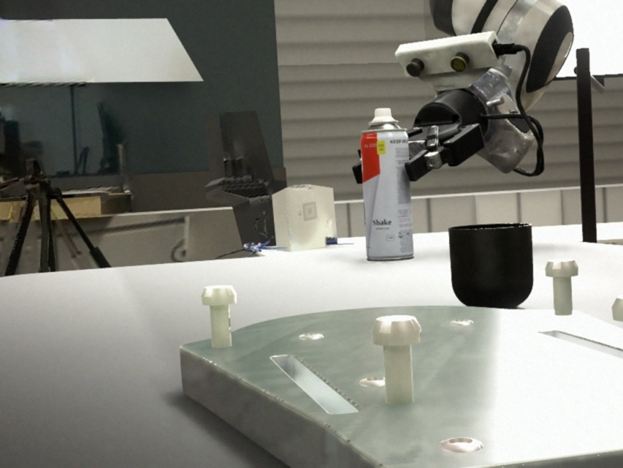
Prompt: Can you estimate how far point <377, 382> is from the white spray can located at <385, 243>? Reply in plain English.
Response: Roughly 71.8cm.

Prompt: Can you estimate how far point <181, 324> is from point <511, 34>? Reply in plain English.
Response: Roughly 66.3cm.

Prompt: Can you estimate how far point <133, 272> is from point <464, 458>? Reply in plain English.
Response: Roughly 87.7cm.

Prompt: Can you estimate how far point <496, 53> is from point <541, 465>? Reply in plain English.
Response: Roughly 90.2cm.

